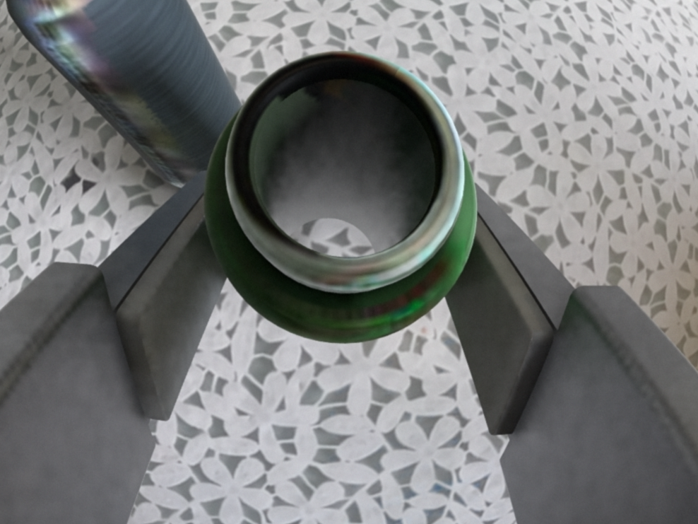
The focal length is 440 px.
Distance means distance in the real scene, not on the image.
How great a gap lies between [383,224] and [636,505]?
0.275 feet

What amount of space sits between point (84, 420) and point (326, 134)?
0.049 m

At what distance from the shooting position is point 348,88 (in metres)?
0.047

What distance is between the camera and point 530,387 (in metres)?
0.048

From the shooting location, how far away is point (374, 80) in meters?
0.044

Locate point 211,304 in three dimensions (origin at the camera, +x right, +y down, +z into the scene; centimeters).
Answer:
(-2.3, 0.7, 7.2)

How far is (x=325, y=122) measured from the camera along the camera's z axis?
57mm

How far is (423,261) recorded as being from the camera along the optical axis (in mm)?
41

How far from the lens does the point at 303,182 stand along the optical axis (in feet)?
0.294

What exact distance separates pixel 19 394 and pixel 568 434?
0.162 ft

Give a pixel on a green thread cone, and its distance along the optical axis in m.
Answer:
(268, 155), 0.052 m

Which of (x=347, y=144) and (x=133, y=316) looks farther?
(x=347, y=144)

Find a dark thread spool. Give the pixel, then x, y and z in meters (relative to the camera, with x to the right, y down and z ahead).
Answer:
(83, 5), at (-0.049, -0.047, 0.060)

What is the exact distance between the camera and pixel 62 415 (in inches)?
1.22

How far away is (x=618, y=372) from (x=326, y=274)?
28 millimetres

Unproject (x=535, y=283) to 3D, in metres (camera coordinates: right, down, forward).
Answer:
(0.024, 0.003, 0.052)

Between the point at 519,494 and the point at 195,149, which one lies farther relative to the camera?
the point at 195,149

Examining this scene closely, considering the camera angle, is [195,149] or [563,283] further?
[195,149]

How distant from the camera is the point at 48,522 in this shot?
0.026 metres
